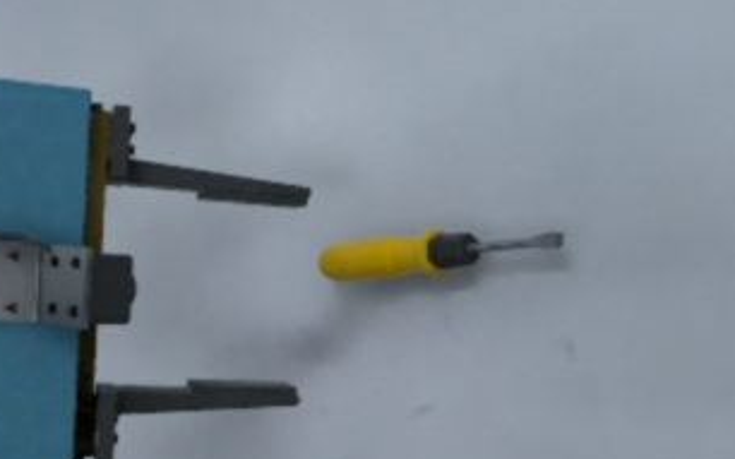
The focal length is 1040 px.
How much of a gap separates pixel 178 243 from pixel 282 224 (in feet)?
0.321

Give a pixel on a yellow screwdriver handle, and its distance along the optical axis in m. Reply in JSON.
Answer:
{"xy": [356, 263], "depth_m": 0.460}

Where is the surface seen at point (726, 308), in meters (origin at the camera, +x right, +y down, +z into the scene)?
(0.120, 0.026, 0.340)

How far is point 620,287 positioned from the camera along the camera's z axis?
0.374 metres

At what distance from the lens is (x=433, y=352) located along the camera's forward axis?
0.444 m

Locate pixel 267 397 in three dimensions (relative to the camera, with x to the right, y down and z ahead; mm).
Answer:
(-39, 67, 413)

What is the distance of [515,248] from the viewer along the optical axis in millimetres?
400

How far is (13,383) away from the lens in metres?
0.377

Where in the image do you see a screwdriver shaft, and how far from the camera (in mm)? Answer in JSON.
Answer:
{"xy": [443, 251], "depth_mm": 423}

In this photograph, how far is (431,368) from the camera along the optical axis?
1.459 ft

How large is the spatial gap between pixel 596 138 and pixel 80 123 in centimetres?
18.7

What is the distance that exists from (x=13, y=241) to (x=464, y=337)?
176 millimetres

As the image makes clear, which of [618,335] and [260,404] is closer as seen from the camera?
[618,335]

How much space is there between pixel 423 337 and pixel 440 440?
0.148 ft

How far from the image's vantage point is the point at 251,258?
553 mm

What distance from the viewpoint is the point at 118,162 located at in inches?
15.51

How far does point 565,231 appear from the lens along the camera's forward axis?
1.298ft
